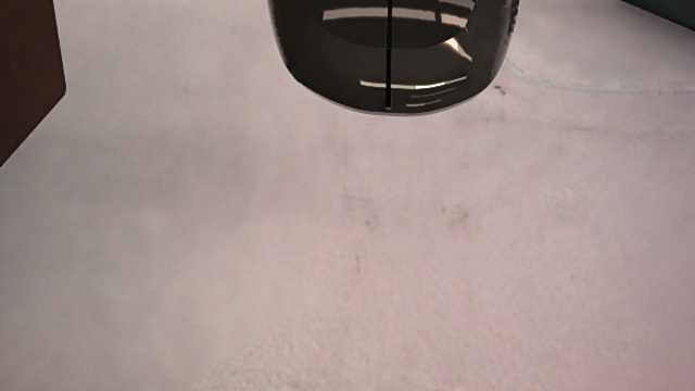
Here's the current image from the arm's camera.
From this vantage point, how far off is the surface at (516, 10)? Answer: Judging by eye, the surface at (516, 10) is 11.9 cm from the camera.
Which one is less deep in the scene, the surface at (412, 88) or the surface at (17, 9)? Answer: In the comparison between the surface at (412, 88) and the surface at (17, 9), the closer to the camera is the surface at (17, 9).
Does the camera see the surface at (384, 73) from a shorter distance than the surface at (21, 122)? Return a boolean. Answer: False
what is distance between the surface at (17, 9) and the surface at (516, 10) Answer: The Euclidean distance from the surface at (17, 9) to the surface at (516, 10) measures 7.1 cm.
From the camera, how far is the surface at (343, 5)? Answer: The distance from the camera to the surface at (343, 5) is 10.8 cm.
